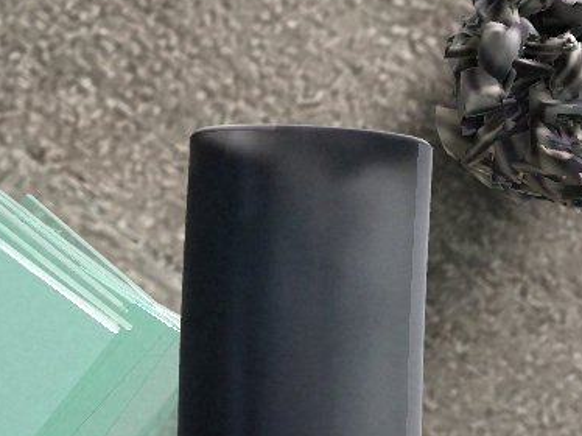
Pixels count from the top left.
Which one's nearer, the black curved cylinder near (333,416) or point (438,337)?
=> The black curved cylinder near (333,416).
Is the separation between the crumpled ball near (543,72) and the camera under 7.7 centimetres?
=> No.
Please report the distance between the lens and point (181,106). No need to be exact. Spell it out.
=> Twenty-two centimetres.
What depth does the camera see point (307,316) at? No need to be exact. Spell it out.
=> Eight centimetres.
Pick the farther one: point (336,101) or point (305,256).
=> Point (336,101).
How far is point (279,214) from where the picture was taken? No need to be exact. Spell it out.
=> Eight centimetres.
